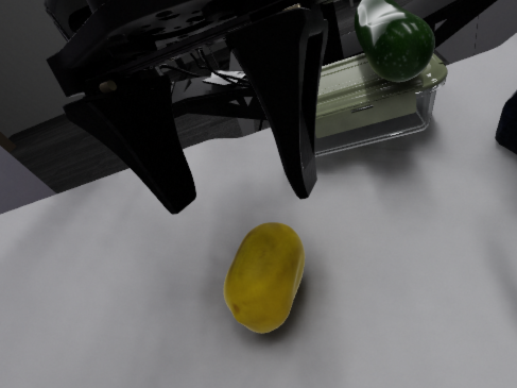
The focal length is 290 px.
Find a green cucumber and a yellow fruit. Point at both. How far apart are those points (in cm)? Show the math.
Green cucumber: at (388, 28), depth ≈ 19.4 cm
Yellow fruit: at (277, 273), depth ≈ 16.6 cm
Offset across the image ≈ 17.2 cm
Depth offset = 19.4 − 16.6 = 2.8 cm
Total distance = √(offset across the image² + depth offset²) = √(17.2² + 2.8²) = 17.4 cm
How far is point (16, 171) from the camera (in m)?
1.043
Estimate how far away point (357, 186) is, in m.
0.249
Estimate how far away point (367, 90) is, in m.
0.240
